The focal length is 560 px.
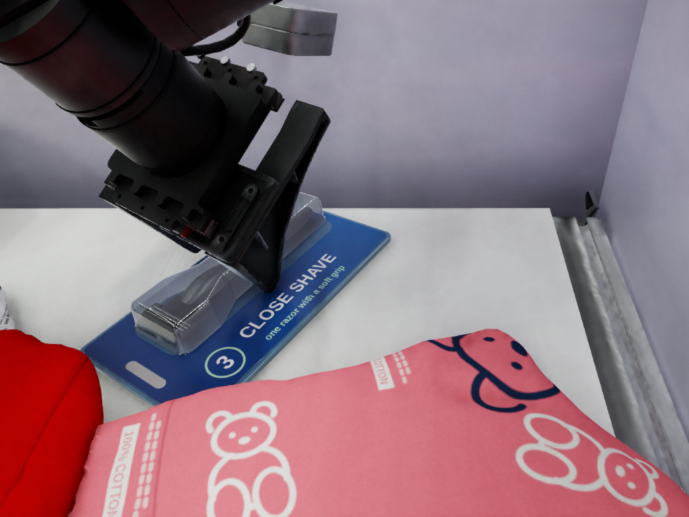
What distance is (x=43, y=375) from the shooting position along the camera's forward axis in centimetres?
26.2

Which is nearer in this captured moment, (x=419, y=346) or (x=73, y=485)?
(x=73, y=485)

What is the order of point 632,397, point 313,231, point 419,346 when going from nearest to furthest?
point 419,346 → point 632,397 → point 313,231

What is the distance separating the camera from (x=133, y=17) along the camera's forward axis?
0.761 feet

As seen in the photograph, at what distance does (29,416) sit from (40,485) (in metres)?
0.04

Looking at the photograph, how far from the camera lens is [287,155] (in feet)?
1.00

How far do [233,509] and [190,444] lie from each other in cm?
3.7

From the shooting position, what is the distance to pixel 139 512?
216 mm

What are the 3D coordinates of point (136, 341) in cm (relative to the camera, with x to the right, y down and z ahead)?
(-12.7, 5.1, 34.1)

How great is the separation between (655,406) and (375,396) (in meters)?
0.17

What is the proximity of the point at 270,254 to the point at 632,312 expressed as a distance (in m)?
0.24

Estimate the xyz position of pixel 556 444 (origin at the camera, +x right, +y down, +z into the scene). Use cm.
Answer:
(8.6, 7.5, 22.6)

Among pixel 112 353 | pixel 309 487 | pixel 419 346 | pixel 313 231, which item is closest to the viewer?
pixel 309 487

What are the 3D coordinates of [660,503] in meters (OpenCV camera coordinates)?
(0.116, 0.089, 0.204)

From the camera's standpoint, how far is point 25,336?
291 millimetres

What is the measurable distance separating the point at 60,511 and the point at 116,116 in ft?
0.54

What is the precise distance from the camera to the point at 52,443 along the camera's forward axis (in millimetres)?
232

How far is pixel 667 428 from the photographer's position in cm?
29.4

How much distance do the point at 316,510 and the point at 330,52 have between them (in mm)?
249

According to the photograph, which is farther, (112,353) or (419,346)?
(112,353)

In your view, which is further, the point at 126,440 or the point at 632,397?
the point at 632,397

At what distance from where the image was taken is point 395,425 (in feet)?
0.78

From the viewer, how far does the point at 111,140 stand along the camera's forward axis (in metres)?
0.27
